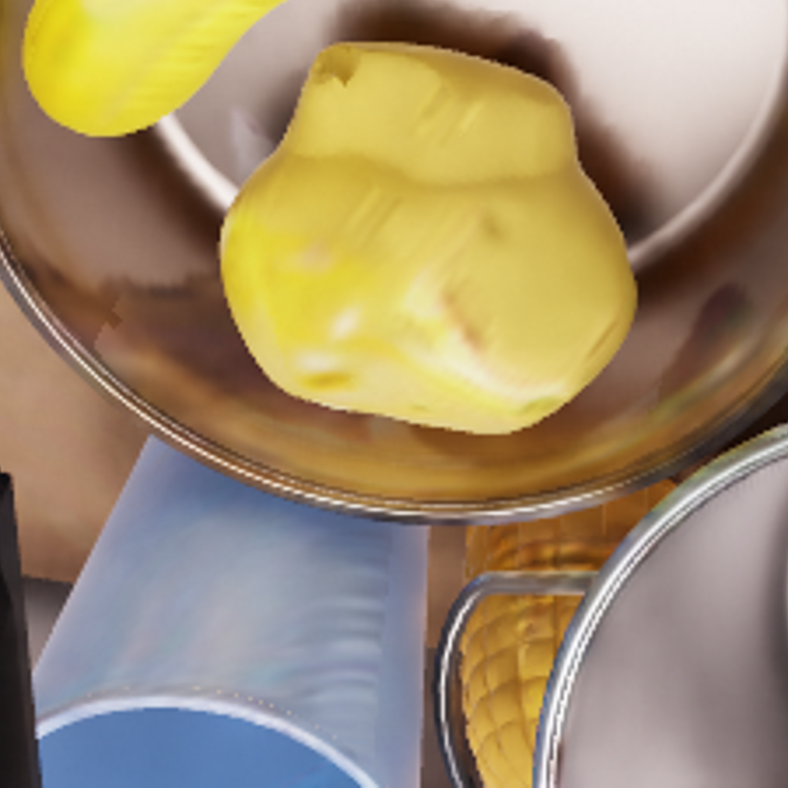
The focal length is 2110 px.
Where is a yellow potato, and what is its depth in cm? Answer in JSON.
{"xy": [474, 271], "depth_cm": 21.6}
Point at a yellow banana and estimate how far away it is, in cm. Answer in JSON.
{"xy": [145, 5], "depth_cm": 20.3}
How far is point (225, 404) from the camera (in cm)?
23.6
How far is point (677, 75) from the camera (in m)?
0.23
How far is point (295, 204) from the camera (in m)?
0.22
